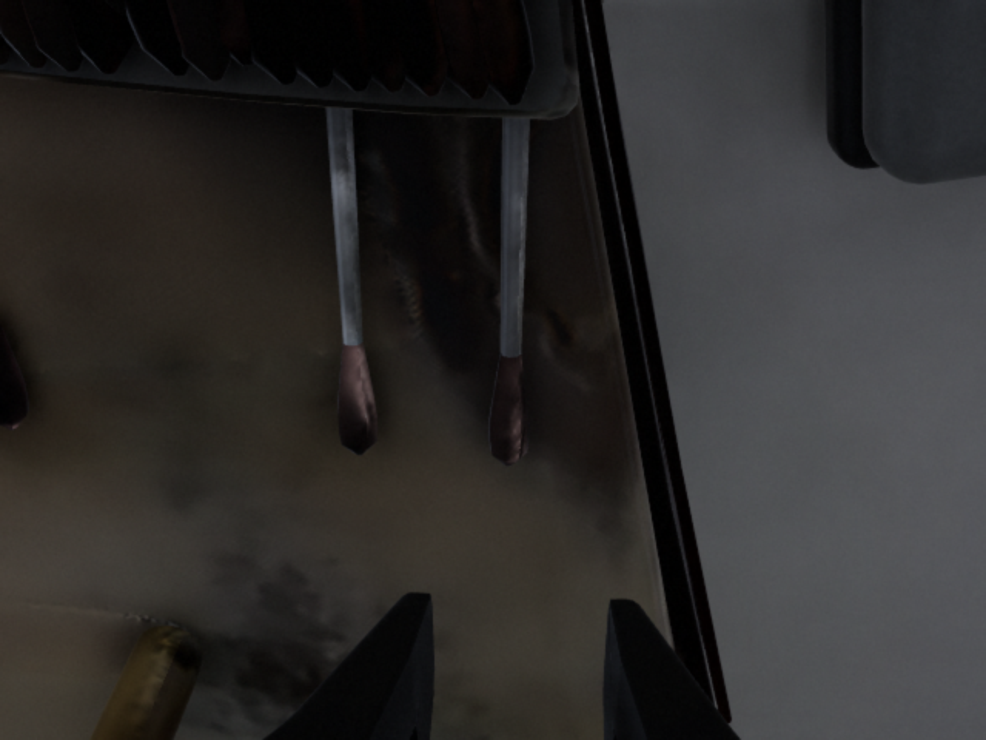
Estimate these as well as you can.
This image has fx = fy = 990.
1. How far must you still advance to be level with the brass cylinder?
Around 3.2 cm to go.
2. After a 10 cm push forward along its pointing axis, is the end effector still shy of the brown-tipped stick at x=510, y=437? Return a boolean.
False
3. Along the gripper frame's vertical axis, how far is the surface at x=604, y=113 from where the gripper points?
In the tool frame, the vertical correction needed to align with the surface at x=604, y=113 is 4.2 cm up.
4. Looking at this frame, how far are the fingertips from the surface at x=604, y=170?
The fingertips are 7.6 cm from the surface at x=604, y=170.
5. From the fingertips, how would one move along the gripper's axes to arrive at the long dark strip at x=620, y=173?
It's 1.5 cm right, 3.1 cm up and 8.2 cm forward.
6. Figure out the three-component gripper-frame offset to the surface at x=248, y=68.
3.2 cm left, 6.0 cm up and 2.5 cm forward to reach the surface at x=248, y=68.
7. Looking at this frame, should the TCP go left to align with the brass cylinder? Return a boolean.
True
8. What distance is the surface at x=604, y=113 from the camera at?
16.8 cm or so.
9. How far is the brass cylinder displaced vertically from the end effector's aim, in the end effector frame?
Just 4.4 cm down.
